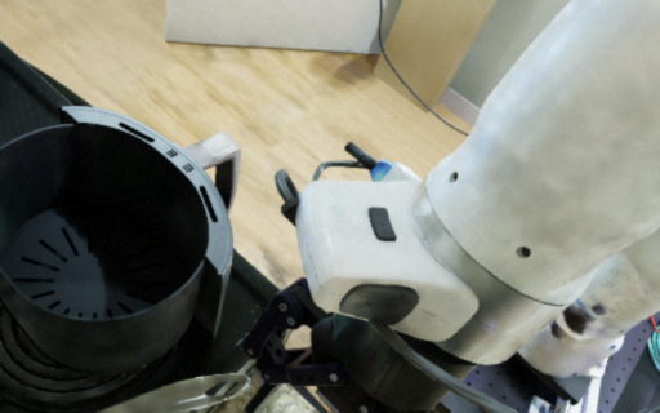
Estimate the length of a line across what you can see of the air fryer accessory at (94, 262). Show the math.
Actual size ≈ 12.9 cm
Edges: (53, 304), (139, 218)
Size in pixels = √((139 − 53)² + (304 − 218)²) = 122 px
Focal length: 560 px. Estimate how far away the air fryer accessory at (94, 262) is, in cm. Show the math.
Distance = focal length × actual size / size in pixels = 560 × 12.9 / 122 = 59.2 cm
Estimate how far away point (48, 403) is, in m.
0.560
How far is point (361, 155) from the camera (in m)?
0.377
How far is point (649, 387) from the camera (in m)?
0.924
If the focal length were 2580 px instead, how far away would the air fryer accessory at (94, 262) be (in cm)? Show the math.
Distance = focal length × actual size / size in pixels = 2580 × 12.9 / 122 = 272.8 cm
